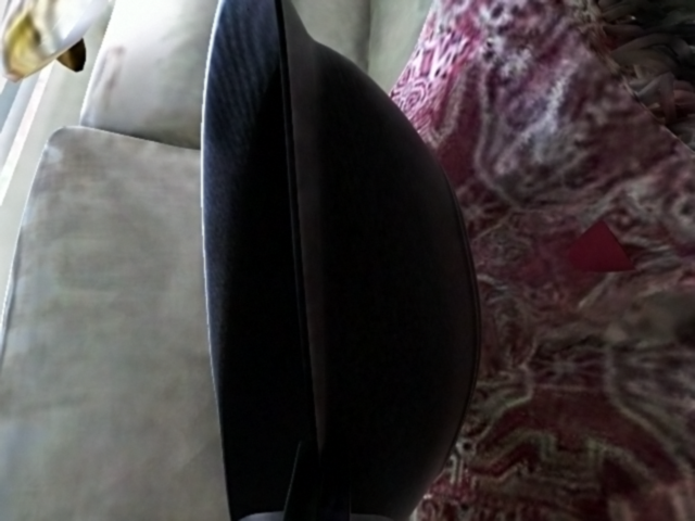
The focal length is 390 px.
Seen from the camera, the black hat located at (391, 289) lies at a depth of 13.4 centimeters.
Going straight from the black hat located at (391, 289) to point (559, 434) covers 15.2 centimeters.
Seen from the camera, point (559, 434) lies at a depth of 21.2 centimeters.
The camera sees point (504, 468) at a depth of 23.0 centimeters.
Relative to the camera, point (392, 426) sits at a depth of 13.1 centimeters.
